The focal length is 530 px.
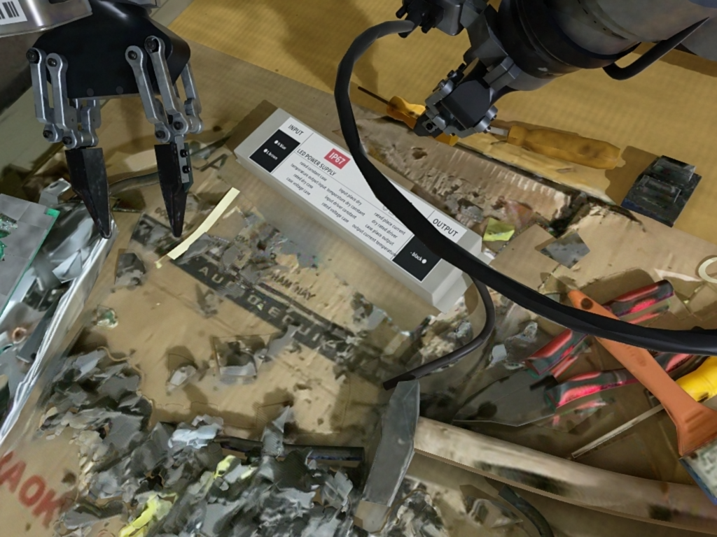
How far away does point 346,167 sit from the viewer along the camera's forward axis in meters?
0.471

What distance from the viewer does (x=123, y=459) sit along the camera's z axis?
16.23 inches

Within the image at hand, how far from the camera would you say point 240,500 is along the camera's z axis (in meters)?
0.379

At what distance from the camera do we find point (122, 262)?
1.609 feet

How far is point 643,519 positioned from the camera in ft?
1.076

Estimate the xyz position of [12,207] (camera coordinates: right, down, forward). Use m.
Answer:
(-0.323, -0.057, 0.493)

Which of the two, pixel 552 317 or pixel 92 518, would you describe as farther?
pixel 92 518

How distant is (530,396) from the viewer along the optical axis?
37.9 centimetres

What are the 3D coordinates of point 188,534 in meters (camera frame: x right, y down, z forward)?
(-0.121, 0.189, 0.375)

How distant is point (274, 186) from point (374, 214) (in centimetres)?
10.8

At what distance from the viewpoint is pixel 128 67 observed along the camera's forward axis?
0.312 meters

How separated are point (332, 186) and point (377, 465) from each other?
234mm

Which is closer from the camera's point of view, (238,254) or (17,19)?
(17,19)

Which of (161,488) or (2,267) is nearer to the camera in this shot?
(161,488)

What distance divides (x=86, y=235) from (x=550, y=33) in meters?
0.440

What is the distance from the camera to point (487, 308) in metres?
0.405

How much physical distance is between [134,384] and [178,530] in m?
0.124
